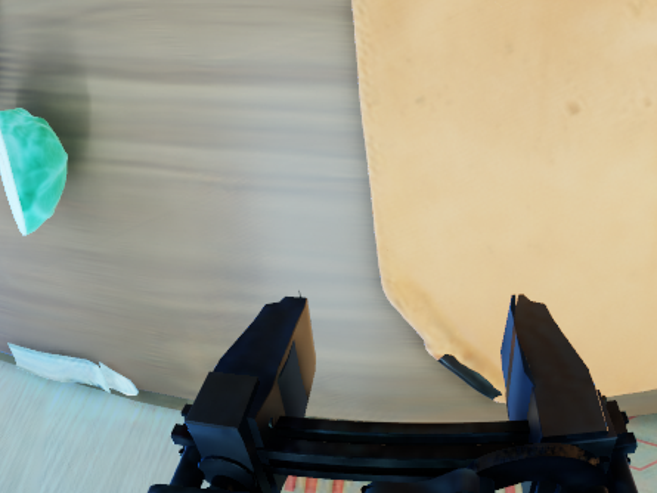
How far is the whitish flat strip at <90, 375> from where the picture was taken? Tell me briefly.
Roughly 32.0 cm.

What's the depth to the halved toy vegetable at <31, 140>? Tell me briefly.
Close to 20.1 cm.

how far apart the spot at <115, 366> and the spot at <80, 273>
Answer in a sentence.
I'd say 6.8 cm.

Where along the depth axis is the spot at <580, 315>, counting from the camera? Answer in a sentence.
Its depth is about 24.5 cm.

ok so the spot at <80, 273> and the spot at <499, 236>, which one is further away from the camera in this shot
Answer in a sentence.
The spot at <80, 273> is further.

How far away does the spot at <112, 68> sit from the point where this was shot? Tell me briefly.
About 21.8 cm.

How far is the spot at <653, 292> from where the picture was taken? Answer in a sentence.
The depth is 23.3 cm.

